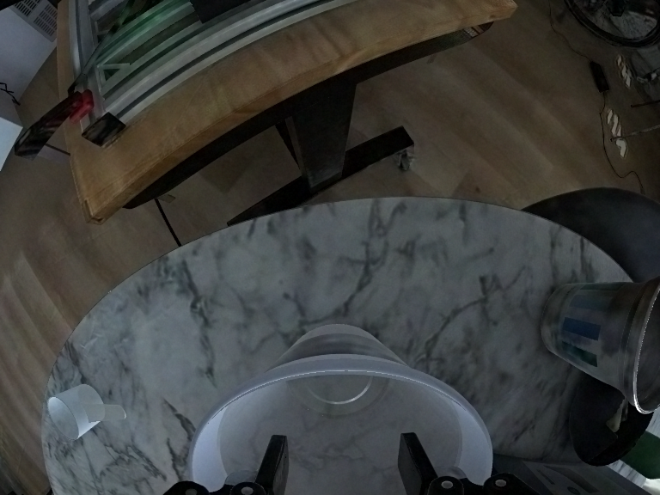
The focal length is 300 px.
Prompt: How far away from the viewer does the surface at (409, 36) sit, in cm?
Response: 27.0

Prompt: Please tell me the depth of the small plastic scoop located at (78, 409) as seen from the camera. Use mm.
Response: 182

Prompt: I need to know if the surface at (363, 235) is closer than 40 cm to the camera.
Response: yes

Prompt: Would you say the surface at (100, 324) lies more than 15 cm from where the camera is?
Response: yes

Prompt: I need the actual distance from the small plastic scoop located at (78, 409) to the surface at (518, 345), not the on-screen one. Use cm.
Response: 40.6

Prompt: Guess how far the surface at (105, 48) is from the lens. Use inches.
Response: 8.8

